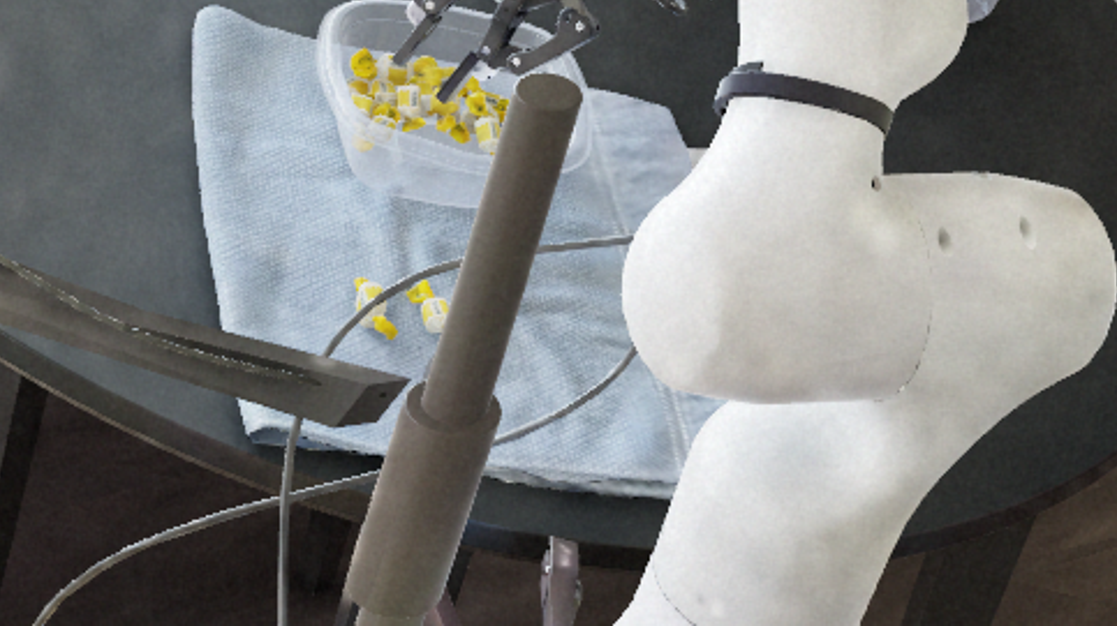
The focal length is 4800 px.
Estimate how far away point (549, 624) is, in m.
2.625
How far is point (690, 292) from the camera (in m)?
2.241
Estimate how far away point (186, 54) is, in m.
3.080
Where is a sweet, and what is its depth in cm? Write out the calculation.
Position in the image: (391, 75)
Edge pixels: (351, 64), (441, 74)
Span in the image = √((441 − 351)² + (74 − 64)²) = 91 px
Actual span ≈ 6.0 cm
Distance = focal length × actual span / span in the image = 4800 × 6.0 / 91 = 316.5 cm
